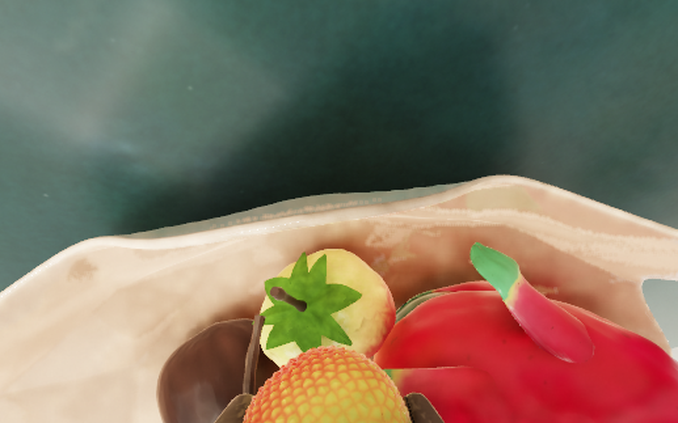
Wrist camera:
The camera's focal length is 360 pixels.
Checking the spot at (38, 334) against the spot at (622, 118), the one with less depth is the spot at (38, 334).
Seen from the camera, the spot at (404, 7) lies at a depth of 8.8 cm.
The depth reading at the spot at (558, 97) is 11.5 cm.
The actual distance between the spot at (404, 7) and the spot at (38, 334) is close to 12.7 cm.
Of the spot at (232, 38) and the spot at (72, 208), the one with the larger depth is the spot at (72, 208).
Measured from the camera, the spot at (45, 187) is 11.6 cm away.
